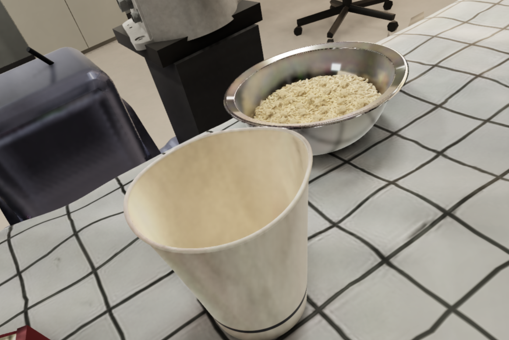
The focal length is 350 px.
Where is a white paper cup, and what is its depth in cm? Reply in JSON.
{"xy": [229, 196], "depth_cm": 18.4}
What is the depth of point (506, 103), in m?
0.254
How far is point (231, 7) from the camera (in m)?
0.492
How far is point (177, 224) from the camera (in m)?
0.173
